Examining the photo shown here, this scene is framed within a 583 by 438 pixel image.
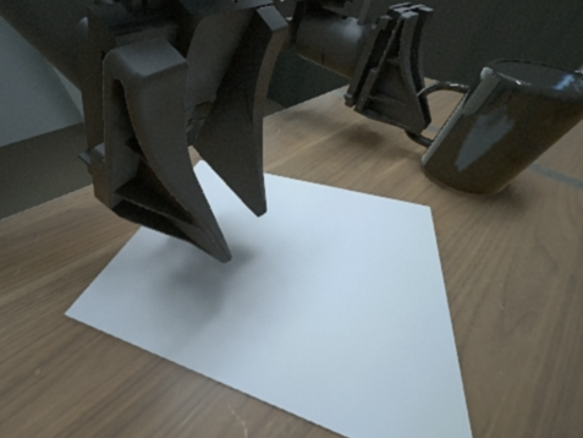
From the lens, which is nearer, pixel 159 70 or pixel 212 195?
pixel 159 70

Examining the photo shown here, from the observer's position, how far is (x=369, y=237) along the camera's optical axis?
23.1 centimetres

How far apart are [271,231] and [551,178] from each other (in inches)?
13.95

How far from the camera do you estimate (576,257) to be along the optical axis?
24.6cm

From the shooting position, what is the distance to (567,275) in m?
0.231

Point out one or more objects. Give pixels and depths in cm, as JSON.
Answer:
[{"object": "black mug", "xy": [551, 102], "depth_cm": 22.0}]

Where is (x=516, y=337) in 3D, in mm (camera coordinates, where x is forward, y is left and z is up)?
(187, -157, -86)

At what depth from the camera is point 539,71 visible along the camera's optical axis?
0.837 ft

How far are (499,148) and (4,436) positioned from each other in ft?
1.424

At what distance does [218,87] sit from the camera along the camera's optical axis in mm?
132

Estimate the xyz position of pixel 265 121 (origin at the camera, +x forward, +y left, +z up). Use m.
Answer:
(0.381, 0.051, 0.161)

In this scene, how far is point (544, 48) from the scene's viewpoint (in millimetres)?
1205

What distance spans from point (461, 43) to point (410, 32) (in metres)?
1.487

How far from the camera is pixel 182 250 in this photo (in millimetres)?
196

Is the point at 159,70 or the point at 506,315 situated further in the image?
the point at 506,315

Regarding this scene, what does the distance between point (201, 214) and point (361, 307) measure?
141 mm

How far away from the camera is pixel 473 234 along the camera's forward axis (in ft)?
0.829

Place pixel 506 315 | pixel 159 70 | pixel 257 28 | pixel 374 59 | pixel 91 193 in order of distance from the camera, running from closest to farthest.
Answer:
1. pixel 159 70
2. pixel 257 28
3. pixel 506 315
4. pixel 91 193
5. pixel 374 59
